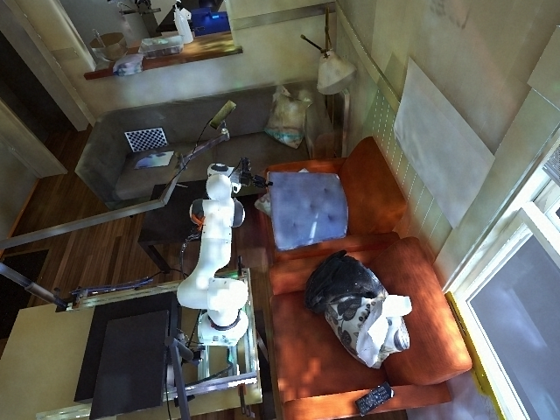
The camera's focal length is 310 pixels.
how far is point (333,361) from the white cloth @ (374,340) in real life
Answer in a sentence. That's roughly 35 cm.
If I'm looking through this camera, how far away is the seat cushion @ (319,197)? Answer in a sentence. The seat cushion @ (319,197) sits about 165 cm away.
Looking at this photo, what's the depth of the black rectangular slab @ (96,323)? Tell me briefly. Somewhere near 136 cm.
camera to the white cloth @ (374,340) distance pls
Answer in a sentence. It's about 127 cm away.
